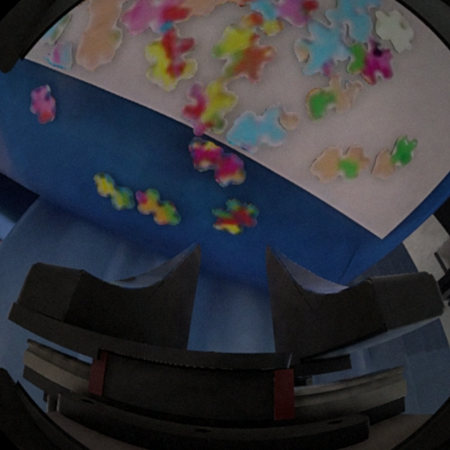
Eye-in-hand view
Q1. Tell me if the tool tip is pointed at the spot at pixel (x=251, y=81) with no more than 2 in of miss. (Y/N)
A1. N

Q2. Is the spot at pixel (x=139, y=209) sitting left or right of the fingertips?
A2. left

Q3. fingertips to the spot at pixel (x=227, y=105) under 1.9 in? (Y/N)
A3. N

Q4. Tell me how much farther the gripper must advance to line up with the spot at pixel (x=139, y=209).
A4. ~1.1 in

